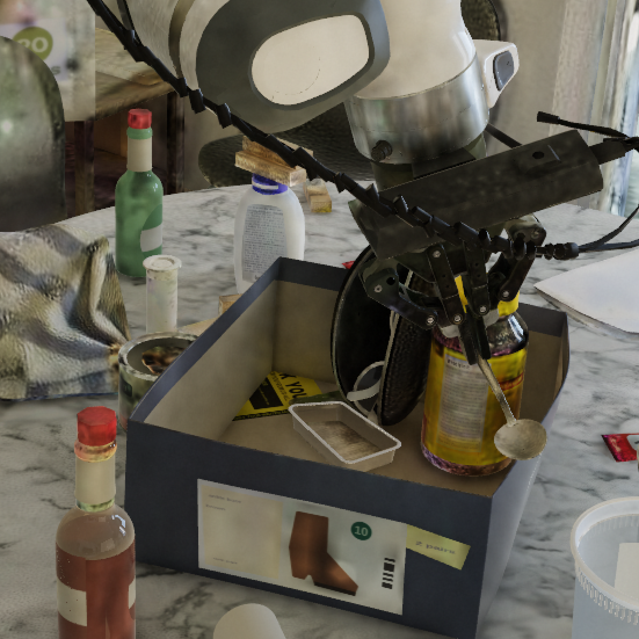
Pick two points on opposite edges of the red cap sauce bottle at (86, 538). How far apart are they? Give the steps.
Physical size ≈ 4.9 cm
Edge pixels: (55, 538), (134, 538)
Apparent size = 134 − 55 = 79 px
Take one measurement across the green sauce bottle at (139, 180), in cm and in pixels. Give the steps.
Physical size ≈ 15.9 cm
Edge pixels: (139, 128), (139, 276)
Apparent size = 276 − 128 = 148 px
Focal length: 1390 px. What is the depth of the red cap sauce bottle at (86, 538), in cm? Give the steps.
Distance = focal length × physical size ÷ apparent size = 1390 × 4.9 ÷ 79 = 86.2 cm
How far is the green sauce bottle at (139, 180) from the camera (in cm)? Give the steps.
Distance = focal length × physical size ÷ apparent size = 1390 × 15.9 ÷ 148 = 149.3 cm
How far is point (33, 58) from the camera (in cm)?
212.0
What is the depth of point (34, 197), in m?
2.161
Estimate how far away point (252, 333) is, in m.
1.226
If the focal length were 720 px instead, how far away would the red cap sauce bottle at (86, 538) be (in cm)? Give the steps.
Distance = focal length × physical size ÷ apparent size = 720 × 4.9 ÷ 79 = 44.7 cm
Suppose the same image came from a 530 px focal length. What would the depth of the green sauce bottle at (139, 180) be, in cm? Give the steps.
Distance = focal length × physical size ÷ apparent size = 530 × 15.9 ÷ 148 = 56.9 cm
